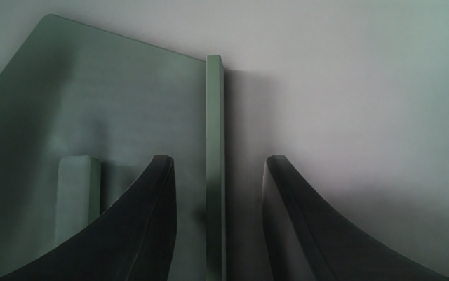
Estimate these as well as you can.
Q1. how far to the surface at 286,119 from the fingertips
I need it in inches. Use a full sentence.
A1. Right now, the surface at 286,119 is 1.4 in from the gripper tips.

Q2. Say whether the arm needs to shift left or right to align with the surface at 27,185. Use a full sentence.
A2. In this image, the surface at 27,185 sits on the gripper's left.

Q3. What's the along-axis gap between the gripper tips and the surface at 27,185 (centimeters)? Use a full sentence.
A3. Moving straight along its axis, the tool tip reaches the level of the surface at 27,185 after 1.6 cm.

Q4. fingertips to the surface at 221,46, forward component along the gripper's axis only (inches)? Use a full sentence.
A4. Only counting the approach direction, the surface at 221,46 is forward of the fingertip plane by 1.9 in.

